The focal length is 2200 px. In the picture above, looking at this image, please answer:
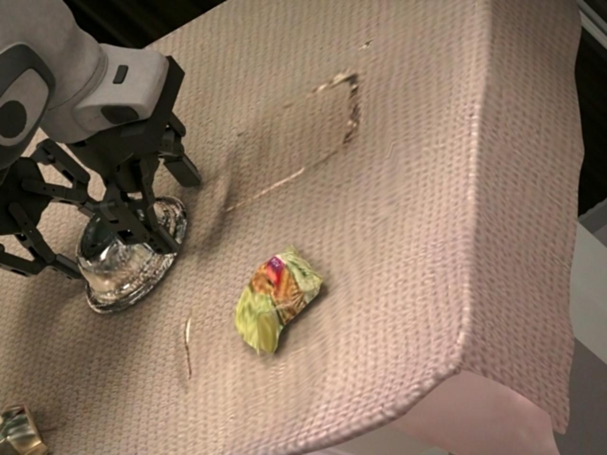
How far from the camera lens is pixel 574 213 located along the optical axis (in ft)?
6.257

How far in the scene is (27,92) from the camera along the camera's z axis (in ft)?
6.048

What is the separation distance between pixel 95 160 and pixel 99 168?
0.038 feet

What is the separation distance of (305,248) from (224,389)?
0.145 metres

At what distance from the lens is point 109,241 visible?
205.9cm

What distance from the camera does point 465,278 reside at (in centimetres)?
174.8

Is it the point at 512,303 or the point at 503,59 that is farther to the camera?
the point at 503,59

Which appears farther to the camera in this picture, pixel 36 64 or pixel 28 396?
pixel 28 396

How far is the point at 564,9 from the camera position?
2048mm

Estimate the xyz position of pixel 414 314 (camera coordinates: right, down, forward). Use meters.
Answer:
(0.089, 0.070, 1.763)

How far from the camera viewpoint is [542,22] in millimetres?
2013

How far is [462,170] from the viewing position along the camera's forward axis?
1827 mm

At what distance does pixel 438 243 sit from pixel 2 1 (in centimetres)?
41.6

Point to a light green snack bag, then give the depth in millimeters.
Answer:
(261, 325), 1840 millimeters

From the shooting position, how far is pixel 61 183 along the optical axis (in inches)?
90.17

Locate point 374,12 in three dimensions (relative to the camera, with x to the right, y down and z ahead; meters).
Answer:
(0.067, -0.202, 2.059)

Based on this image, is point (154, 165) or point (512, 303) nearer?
point (512, 303)

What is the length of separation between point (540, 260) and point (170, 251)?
0.378m
